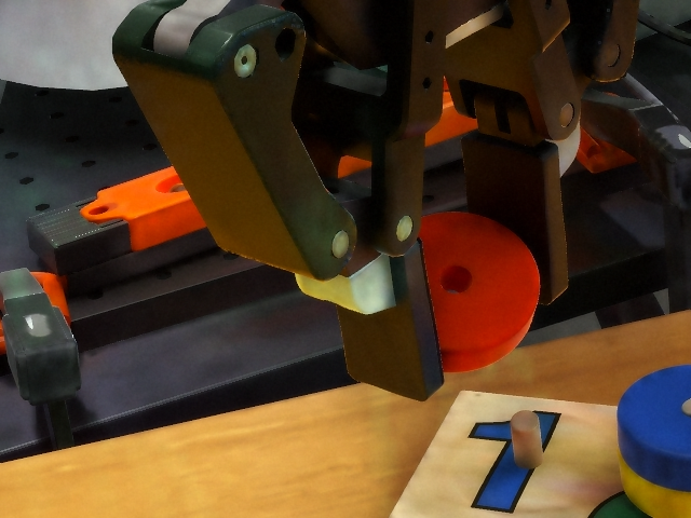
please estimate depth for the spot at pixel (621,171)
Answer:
78.7 centimetres
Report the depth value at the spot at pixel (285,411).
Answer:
54.6 centimetres
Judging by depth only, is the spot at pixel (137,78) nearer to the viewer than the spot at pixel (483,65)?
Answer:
yes
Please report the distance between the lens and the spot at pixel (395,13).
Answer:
39.5 centimetres
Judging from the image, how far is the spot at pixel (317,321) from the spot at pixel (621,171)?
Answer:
13.4 centimetres
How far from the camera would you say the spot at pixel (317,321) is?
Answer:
73.7 centimetres
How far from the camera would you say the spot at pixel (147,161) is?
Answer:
82.9 centimetres
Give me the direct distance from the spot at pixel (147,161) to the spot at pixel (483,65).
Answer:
40.1 centimetres
